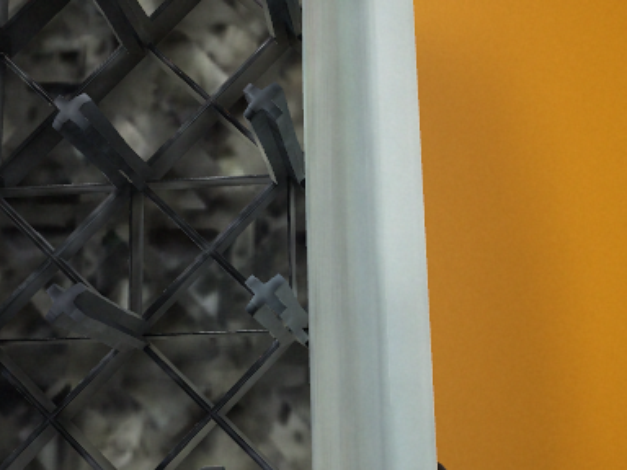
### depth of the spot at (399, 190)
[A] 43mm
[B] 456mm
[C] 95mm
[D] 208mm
[C]

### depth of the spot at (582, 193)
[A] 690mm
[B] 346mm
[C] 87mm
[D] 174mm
[D]

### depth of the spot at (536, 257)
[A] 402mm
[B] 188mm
[B]

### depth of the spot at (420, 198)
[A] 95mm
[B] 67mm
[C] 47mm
[A]

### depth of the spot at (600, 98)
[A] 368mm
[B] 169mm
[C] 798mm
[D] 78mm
[B]

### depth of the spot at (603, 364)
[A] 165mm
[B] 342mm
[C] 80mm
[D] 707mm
[A]

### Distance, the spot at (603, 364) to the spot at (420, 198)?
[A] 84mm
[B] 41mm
[A]

